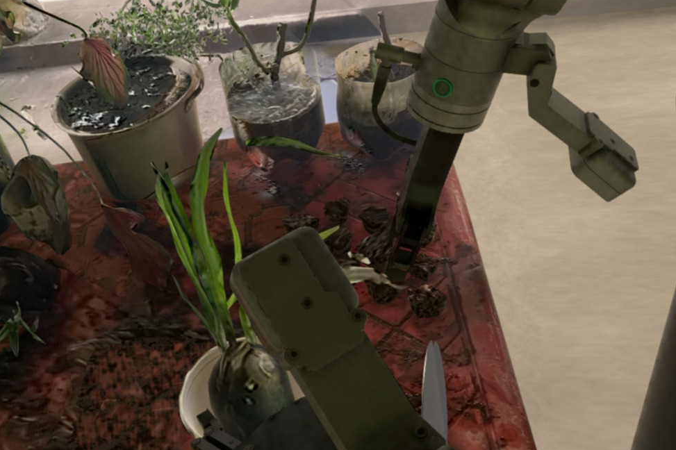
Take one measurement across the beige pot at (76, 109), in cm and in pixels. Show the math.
Real size ≈ 24.8 cm
Edges: (104, 193), (168, 6)
Size in the image = √((168 - 104)² + (193 - 6)²) = 198 px
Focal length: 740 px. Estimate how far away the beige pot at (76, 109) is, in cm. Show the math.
Distance = focal length · real size / size in the image = 740 · 24.8 / 198 = 92.7 cm
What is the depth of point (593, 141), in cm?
50.6
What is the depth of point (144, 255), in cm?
72.5
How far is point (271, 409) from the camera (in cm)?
53.0
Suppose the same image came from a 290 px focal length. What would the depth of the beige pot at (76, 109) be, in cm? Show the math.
Distance = focal length · real size / size in the image = 290 · 24.8 / 198 = 36.3 cm
